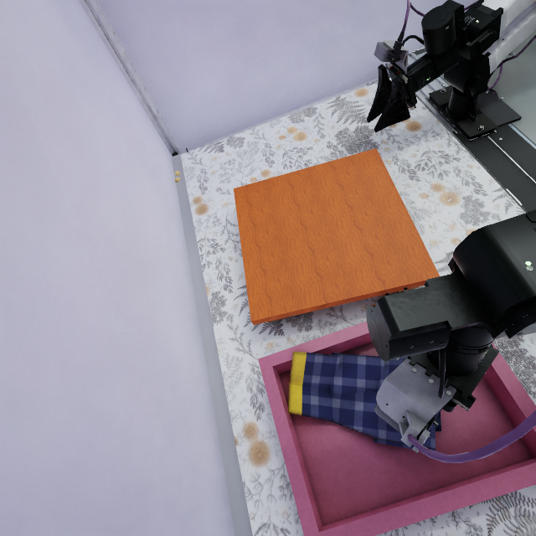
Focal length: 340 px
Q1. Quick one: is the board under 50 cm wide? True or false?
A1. true

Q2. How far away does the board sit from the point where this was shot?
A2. 73.6 cm

